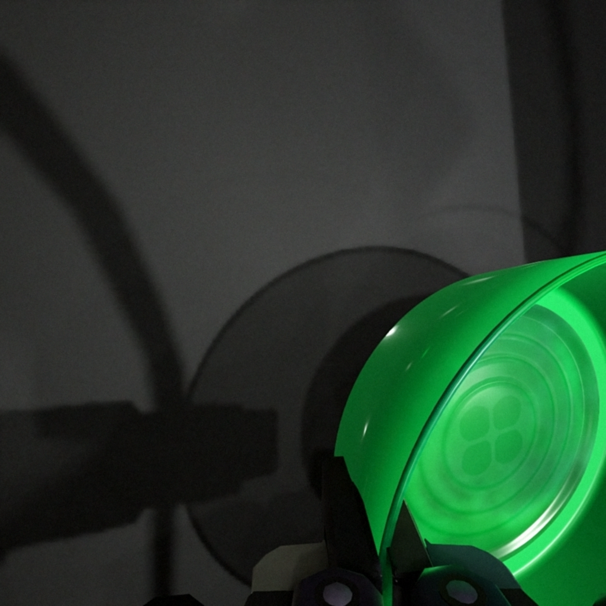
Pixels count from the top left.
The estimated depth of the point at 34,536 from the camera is 4 inches.
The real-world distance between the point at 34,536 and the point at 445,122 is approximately 7 inches.
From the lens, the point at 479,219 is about 6 inches away.
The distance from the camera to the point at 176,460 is 5 inches.
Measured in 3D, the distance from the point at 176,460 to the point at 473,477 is 3 inches.
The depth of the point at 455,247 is 6 inches.
